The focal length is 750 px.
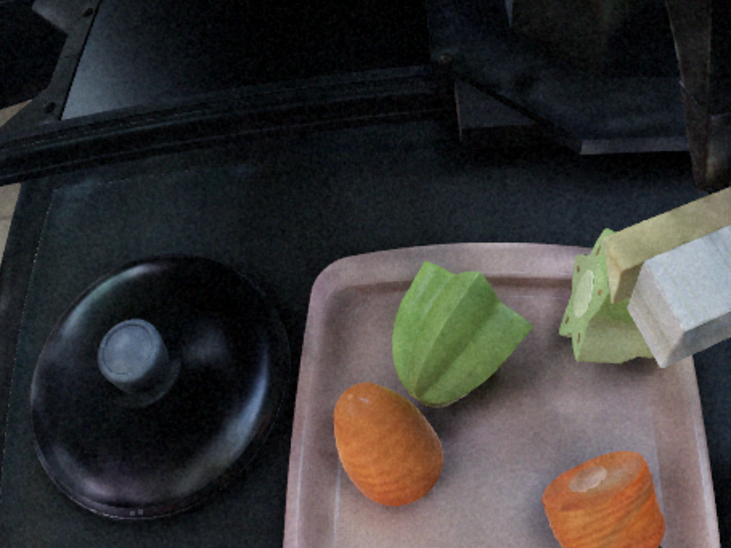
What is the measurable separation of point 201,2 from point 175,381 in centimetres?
26.5

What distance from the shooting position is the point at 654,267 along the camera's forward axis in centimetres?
17.0

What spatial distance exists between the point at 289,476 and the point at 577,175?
18.5 centimetres

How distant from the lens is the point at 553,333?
288 millimetres

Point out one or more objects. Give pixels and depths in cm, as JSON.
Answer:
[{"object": "green toy food", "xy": [439, 328], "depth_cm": 24.9}, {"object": "black round cookware", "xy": [187, 375], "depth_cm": 28.4}, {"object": "orange toy carrot", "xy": [587, 510], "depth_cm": 21.8}]

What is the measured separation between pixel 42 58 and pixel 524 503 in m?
0.529

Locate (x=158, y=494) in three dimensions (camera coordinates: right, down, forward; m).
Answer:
(-0.078, 0.078, 0.262)

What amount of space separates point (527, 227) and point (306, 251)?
97 mm

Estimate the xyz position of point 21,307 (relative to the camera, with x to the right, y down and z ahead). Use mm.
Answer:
(-164, 13, 333)

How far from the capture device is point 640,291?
0.183 m

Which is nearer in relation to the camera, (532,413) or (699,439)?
(699,439)

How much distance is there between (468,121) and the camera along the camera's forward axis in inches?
12.63

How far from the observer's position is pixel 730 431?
0.846 ft

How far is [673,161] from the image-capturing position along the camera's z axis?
1.092 ft

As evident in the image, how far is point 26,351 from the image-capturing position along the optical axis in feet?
1.039

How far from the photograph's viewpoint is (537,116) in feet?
1.029
